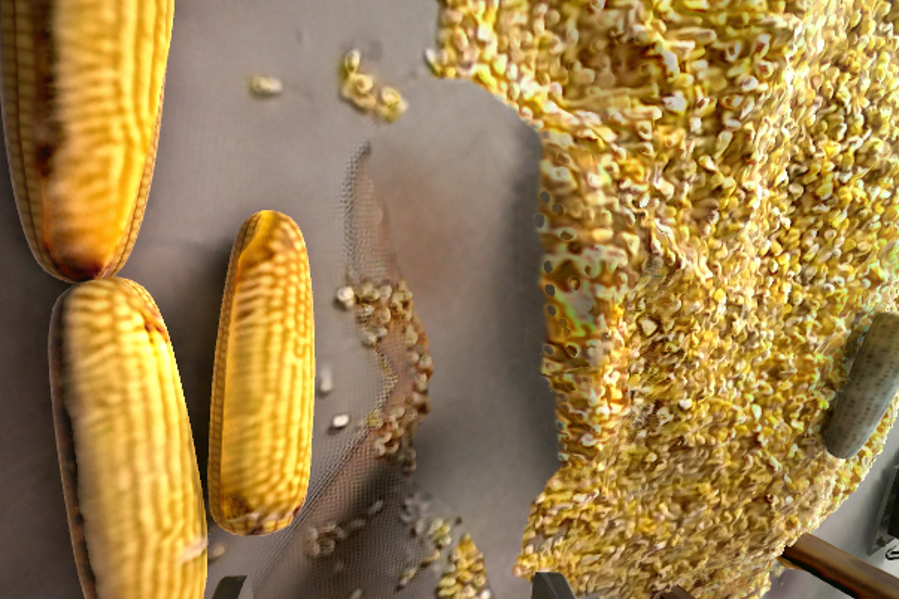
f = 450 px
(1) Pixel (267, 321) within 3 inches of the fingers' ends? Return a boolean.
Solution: false
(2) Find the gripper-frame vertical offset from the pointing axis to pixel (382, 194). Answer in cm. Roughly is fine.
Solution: up by 11
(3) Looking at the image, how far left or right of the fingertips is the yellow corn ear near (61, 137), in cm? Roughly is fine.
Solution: left by 12
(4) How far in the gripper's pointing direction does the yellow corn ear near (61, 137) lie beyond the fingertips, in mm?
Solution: 76
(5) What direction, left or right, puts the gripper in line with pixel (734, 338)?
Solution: right
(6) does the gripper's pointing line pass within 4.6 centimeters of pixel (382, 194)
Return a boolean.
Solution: false
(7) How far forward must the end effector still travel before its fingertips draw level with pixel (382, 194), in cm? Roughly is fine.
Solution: 18
